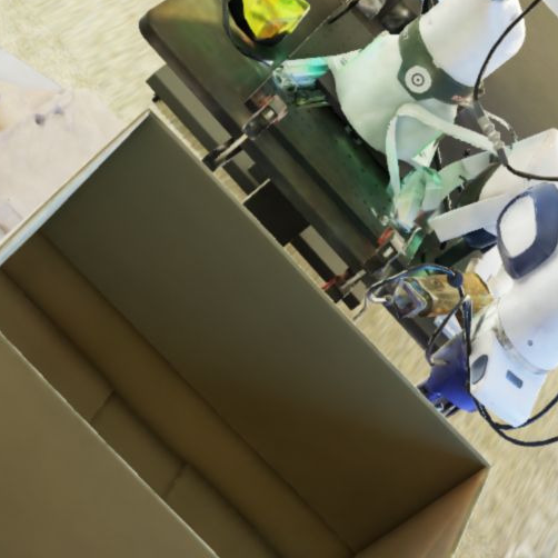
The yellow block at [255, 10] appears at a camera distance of 213 centimeters.
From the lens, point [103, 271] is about 157 centimeters away.
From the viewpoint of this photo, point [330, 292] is 206 centimeters away.
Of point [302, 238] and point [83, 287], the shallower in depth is point [83, 287].
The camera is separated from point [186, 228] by 152 centimeters.
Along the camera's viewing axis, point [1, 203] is 168 centimeters out.
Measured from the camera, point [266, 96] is 210 centimeters away.
